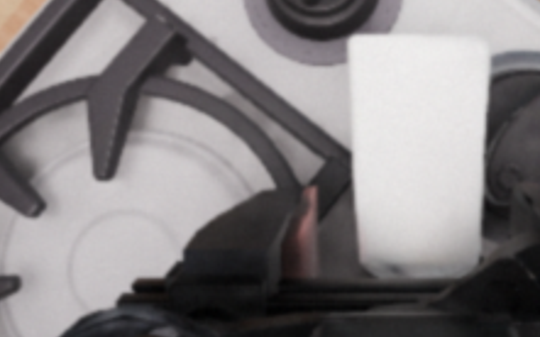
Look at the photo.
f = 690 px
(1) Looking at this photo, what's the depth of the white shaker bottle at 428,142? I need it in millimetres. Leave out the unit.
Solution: 161
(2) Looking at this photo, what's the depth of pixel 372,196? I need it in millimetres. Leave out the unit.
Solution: 164
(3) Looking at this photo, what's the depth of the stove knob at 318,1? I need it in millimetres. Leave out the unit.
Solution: 199
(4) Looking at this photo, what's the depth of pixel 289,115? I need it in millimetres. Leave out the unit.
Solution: 203
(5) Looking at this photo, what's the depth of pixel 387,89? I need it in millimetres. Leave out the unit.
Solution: 163
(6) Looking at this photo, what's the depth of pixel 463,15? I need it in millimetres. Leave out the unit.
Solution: 206
